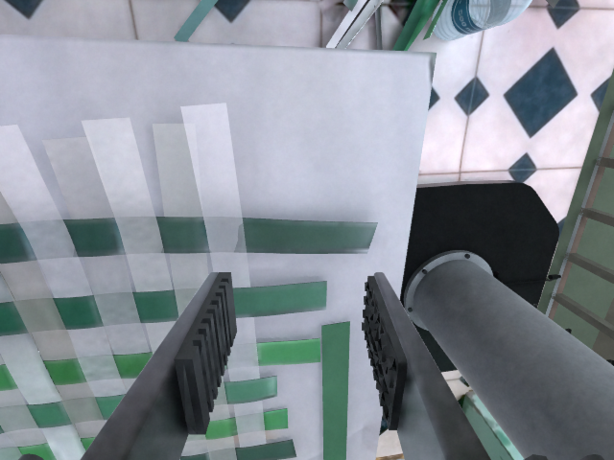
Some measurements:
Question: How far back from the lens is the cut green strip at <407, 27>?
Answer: about 540 millimetres

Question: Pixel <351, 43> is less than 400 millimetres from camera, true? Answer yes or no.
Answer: no

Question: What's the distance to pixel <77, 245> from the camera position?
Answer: about 147 millimetres

